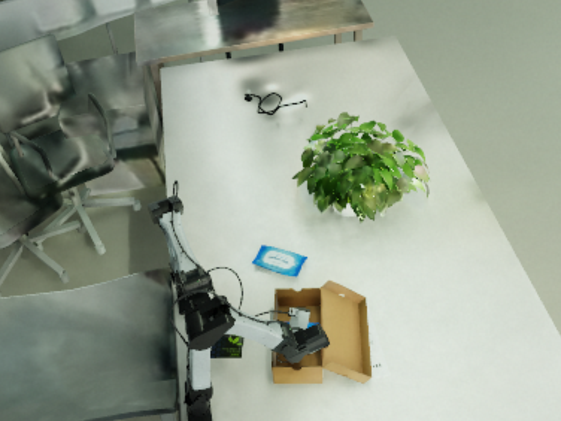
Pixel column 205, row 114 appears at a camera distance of 3.0 m.
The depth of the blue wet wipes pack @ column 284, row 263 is 2.2 m.
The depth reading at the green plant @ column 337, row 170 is 2.2 m.
